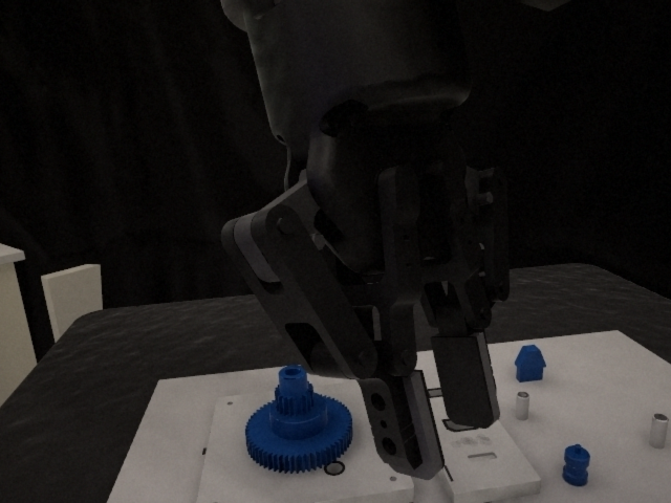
1. Would you say the small blue peg @ column 574, row 467 sits under 100 mm away from the camera?
no
2. Distance between the small blue peg @ column 574, row 467 and the large blue gear @ column 333, row 433 please
[mm] Tell me briefly.
approx 128 mm
3. At what distance from the camera does the small blue block @ column 528, row 354 appear in mm? Tell me briefly.
Close to 349 mm.
4. please estimate depth for the large blue gear @ column 333, row 433
[mm] Answer in a sentence.
The depth is 282 mm.
5. Is it the surface at column 330, row 117 or the surface at column 213, row 334 that's farther from the camera? Answer in a sentence.
I think the surface at column 213, row 334.
6. whats closer to the camera the surface at column 417, row 339 or the surface at column 607, row 380
Answer in a sentence.
I'd say the surface at column 607, row 380.
7. distance camera the surface at column 483, row 403
[mm] Answer in a sentence.
It's about 195 mm away.
8. Find the depth of the surface at column 571, row 449. [mm] Tell me briefly.
261 mm or so.
